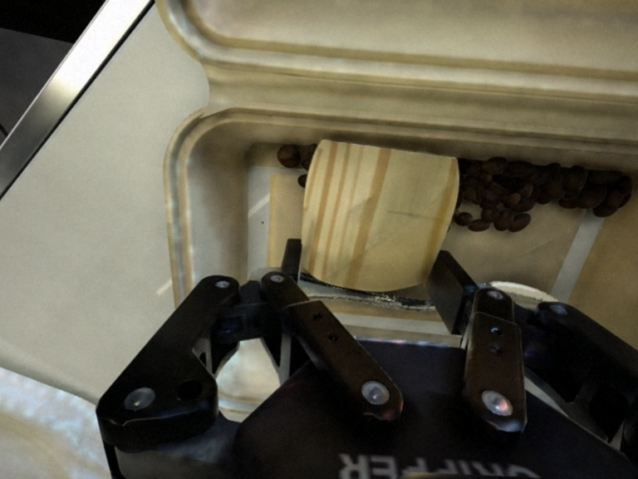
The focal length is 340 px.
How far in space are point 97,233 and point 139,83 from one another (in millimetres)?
88

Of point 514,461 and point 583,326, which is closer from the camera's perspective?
point 514,461

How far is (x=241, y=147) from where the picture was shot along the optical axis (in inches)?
6.37

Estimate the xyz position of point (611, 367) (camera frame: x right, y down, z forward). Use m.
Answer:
(0.079, 0.035, 0.096)

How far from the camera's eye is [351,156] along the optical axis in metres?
0.138

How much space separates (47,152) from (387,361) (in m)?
0.195

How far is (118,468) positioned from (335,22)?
14.5cm

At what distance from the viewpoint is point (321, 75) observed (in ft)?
0.372

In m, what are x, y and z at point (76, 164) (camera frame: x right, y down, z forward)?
(-0.129, -0.040, 0.171)

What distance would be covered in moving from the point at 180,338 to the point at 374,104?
0.098 metres

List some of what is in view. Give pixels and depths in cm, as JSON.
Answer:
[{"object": "wooden plaque", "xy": [352, 229], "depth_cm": 15.1}]

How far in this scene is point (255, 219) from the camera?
18.4cm

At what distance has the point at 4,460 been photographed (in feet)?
0.851

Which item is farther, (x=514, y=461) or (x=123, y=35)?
(x=123, y=35)

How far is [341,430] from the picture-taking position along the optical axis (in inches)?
2.73

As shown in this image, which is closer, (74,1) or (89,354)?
(89,354)

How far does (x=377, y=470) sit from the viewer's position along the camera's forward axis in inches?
2.47

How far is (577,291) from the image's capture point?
0.662 ft
